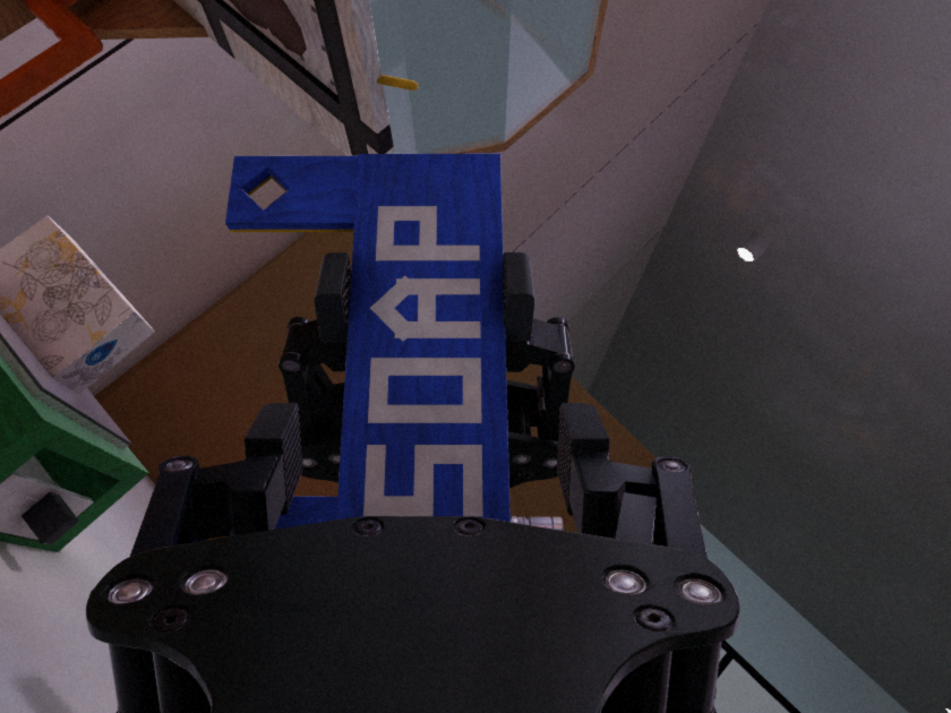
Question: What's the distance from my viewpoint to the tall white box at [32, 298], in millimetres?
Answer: 468 millimetres

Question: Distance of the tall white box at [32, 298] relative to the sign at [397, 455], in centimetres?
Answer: 36.8 centimetres

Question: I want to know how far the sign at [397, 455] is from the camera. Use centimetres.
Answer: 19.7 centimetres

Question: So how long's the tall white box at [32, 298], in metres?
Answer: 0.105 metres

